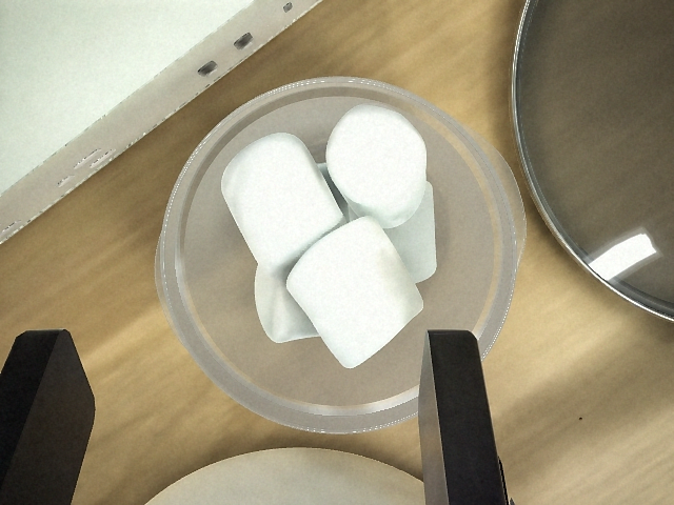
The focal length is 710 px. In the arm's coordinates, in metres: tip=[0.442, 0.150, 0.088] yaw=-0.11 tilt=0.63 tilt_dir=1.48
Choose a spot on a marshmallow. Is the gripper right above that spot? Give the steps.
Marshmallow: pixel (370, 306)
Spot straight below the gripper: (293, 280)
Error right in the image ≈ 0.020 m
Error up in the image ≈ -0.006 m
Image right, in the arm's axes = (cos(yaw), sin(yaw)) = (cos(-0.11), sin(-0.11)) = (0.994, -0.110)
Image up, in the arm's axes = (-sin(yaw), cos(yaw)) = (0.110, 0.994)
Move = error right · image right + error up · image up = 0.020 · (0.994, -0.110) + (-0.006) · (0.110, 0.994) = (0.019, -0.008) m
Target = tip + move = (0.442, 0.150) + (0.019, -0.008) = (0.461, 0.142) m
Length of the move = √(0.019² + (-0.008)²) = 0.021 m
Lined up (within 0.02 m)? 0.021 ≥ 0.02, so no
